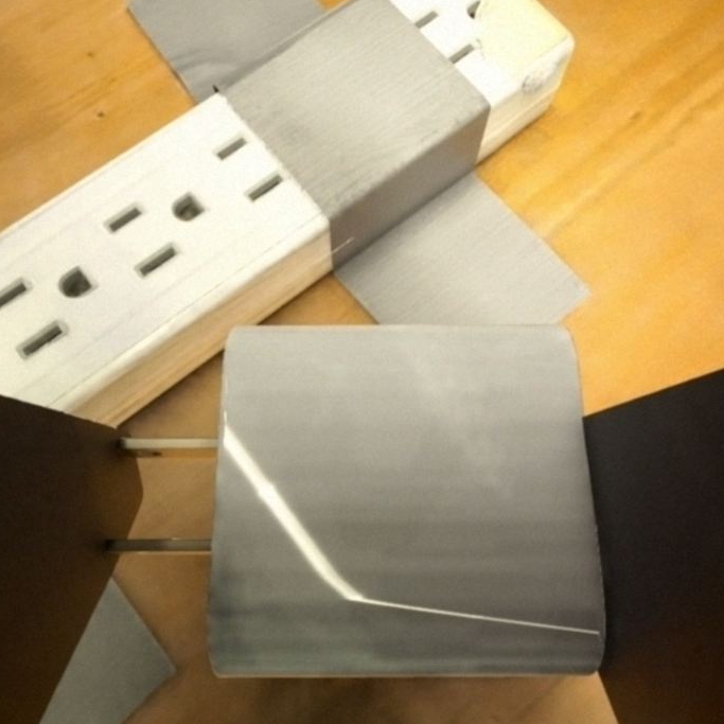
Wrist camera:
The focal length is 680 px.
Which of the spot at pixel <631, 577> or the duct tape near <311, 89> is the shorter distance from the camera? The spot at pixel <631, 577>.
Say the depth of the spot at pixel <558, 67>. 167 mm.
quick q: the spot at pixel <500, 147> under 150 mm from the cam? No.
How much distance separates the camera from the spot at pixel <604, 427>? 70 mm.
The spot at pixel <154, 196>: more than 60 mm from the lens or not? Yes.
